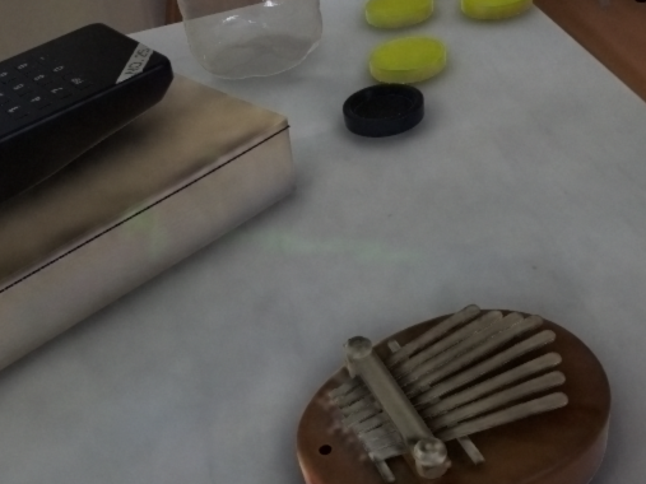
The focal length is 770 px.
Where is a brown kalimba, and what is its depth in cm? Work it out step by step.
Location: (403, 418)
Opposite edges: (302, 470), (608, 385)
Span in the image = √((608 - 302)² + (470 - 385)²) = 318 px
True span ≈ 6.8 cm
Distance = focal length × true span / span in the image = 770 × 6.8 / 318 = 16.5 cm
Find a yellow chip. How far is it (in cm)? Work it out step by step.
Location: (410, 56)
Opposite edges: (369, 60), (445, 60)
Span in the image = 445 - 369 = 76 px
True span ≈ 3.2 cm
Distance = focal length × true span / span in the image = 770 × 3.2 / 76 = 32.4 cm
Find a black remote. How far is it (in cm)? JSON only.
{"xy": [4, 153], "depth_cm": 22.9}
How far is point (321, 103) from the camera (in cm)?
32.4
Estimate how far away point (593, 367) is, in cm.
17.1
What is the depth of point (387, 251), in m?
0.243
